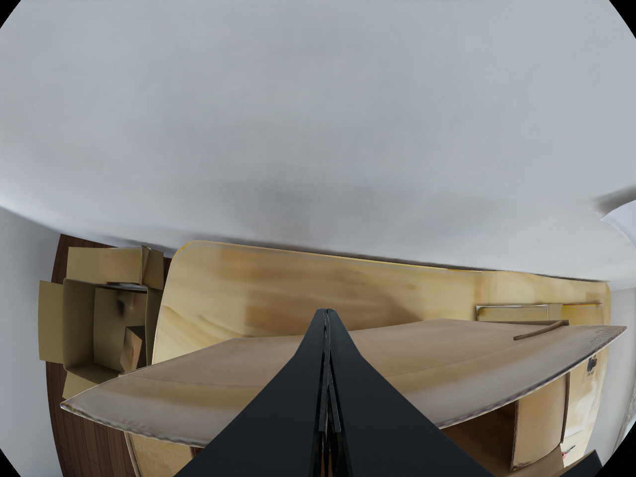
In the real scene, pixel (x=386, y=329) and pixel (x=392, y=452) are separated by 37 centimeters, point to point.
Of pixel (x=189, y=389) and pixel (x=540, y=295), the camera is farther from pixel (x=540, y=295).
In this image, pixel (x=139, y=261) is behind pixel (x=241, y=369) by roughly 58 centimeters.
